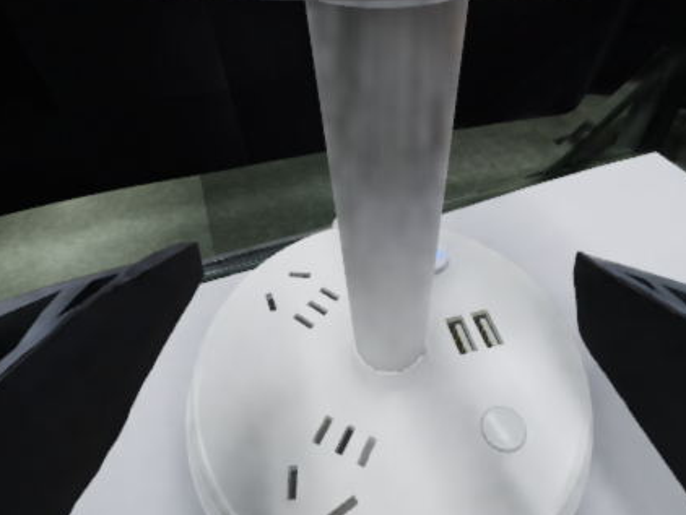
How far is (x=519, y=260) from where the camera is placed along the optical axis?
19.4cm

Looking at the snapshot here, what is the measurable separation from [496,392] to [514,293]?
0.04 meters

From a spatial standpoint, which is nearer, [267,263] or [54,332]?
[54,332]

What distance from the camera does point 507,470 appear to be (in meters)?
0.11

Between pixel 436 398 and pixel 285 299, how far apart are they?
0.06m

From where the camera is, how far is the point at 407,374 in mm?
125

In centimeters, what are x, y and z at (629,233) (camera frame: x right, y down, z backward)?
(13.4, -1.1, -20.0)

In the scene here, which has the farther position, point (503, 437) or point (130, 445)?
point (130, 445)

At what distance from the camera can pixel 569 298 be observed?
0.18 meters

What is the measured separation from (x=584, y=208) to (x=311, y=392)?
16.4cm

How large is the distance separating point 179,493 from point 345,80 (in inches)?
5.23

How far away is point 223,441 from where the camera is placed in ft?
0.40

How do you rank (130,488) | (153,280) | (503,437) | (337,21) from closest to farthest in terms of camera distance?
1. (337,21)
2. (153,280)
3. (503,437)
4. (130,488)

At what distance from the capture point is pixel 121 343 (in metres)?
0.08

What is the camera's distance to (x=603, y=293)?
8.0cm

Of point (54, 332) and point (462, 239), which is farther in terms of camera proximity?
point (462, 239)

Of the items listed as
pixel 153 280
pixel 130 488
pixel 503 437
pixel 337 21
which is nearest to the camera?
pixel 337 21

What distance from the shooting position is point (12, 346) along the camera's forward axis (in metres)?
0.07

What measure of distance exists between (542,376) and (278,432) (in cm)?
7.4

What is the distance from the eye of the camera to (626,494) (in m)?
0.13

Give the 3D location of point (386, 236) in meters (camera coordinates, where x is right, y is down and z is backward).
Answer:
(0.008, -0.004, -0.084)

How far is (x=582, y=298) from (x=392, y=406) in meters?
0.06

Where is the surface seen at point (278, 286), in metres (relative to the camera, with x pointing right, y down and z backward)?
(-0.021, 0.009, -0.155)
